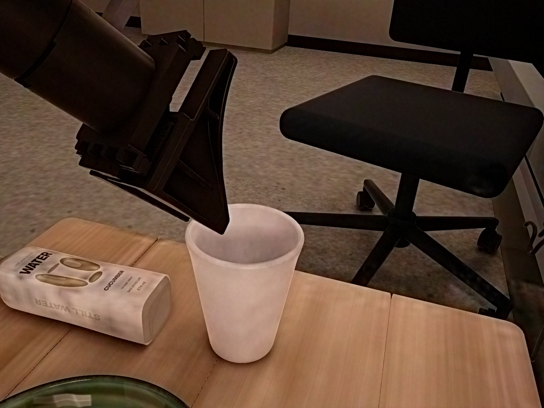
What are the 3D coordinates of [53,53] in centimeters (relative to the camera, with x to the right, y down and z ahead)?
(-11.0, -7.6, 23.6)

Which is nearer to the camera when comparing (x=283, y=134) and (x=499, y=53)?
(x=283, y=134)

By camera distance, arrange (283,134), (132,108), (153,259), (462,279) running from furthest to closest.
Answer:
(462,279) → (283,134) → (153,259) → (132,108)

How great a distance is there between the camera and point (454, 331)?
507 millimetres

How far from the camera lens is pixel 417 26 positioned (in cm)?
132.8

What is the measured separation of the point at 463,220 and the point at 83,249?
44.10 inches

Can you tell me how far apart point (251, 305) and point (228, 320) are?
1.13 inches

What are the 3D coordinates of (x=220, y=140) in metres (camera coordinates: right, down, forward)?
(-0.033, -0.041, 0.303)

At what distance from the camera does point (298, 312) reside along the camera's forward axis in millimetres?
518

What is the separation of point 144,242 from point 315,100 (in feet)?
2.134

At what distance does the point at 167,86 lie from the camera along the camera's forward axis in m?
0.271

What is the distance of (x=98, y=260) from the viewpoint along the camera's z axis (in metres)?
0.580

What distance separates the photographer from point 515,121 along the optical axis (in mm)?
1074

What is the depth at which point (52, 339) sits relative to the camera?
463 mm

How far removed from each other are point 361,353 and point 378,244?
2.518ft

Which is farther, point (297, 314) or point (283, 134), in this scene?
point (283, 134)

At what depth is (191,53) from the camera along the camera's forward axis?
278 mm

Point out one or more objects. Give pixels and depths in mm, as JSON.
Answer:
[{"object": "white cup", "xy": [239, 269], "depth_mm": 369}, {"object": "chair", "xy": [481, 131], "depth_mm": 1000}, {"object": "white water bottle", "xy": [148, 301], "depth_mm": 442}]
